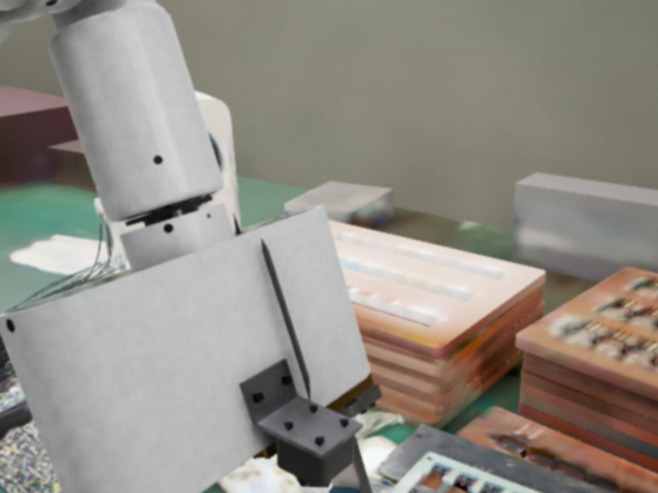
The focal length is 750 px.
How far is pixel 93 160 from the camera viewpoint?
11.94 inches

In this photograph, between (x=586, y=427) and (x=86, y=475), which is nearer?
(x=86, y=475)

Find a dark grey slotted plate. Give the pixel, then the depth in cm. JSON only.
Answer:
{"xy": [403, 458], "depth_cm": 56.3}

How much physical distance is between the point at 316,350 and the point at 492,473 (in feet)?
0.864

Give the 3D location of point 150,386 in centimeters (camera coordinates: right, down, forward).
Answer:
(-6.5, 5.1, 27.3)

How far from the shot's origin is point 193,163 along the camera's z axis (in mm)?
303

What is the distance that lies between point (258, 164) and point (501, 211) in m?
0.508

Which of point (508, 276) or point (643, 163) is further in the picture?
point (643, 163)

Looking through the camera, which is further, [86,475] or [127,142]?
[127,142]

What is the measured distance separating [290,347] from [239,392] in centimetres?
3.5

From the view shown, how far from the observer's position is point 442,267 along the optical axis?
759 millimetres

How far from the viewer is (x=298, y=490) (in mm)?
544

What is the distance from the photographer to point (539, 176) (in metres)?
0.946

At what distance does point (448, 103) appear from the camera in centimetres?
112.2

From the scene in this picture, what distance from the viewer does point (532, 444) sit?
1.903ft

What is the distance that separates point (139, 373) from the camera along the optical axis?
27.1cm

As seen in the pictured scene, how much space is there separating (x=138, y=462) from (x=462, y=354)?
1.304 feet

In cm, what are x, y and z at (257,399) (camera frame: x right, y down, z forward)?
(-2.9, 6.2, 30.3)
